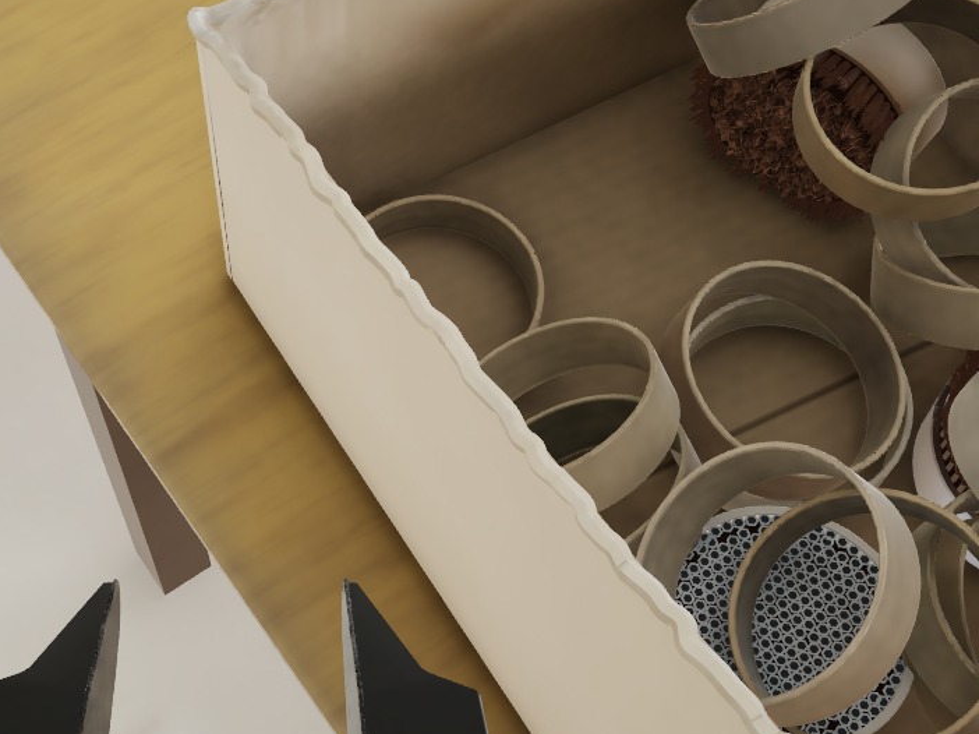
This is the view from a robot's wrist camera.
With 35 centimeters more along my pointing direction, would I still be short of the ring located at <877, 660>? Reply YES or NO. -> NO
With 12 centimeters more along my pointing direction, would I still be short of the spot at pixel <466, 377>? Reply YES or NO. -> YES
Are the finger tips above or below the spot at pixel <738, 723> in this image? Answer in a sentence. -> In the image, the finger tips are above the spot at pixel <738, 723>.
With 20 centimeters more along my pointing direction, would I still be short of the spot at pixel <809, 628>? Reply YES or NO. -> YES
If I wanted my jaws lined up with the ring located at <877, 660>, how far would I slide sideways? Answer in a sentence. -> Taken left-right from the claw, the ring located at <877, 660> is located 194 millimeters to the right.
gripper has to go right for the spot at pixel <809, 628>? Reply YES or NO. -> YES
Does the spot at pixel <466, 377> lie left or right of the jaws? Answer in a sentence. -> With respect to the fingers, the spot at pixel <466, 377> is located on the right.
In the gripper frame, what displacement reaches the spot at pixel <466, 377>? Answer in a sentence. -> Shift 65 millimeters to the right, 94 millimeters down and 276 millimeters forward.
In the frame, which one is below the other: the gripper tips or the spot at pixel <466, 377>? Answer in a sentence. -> The gripper tips appear below the spot at pixel <466, 377> in the frame.
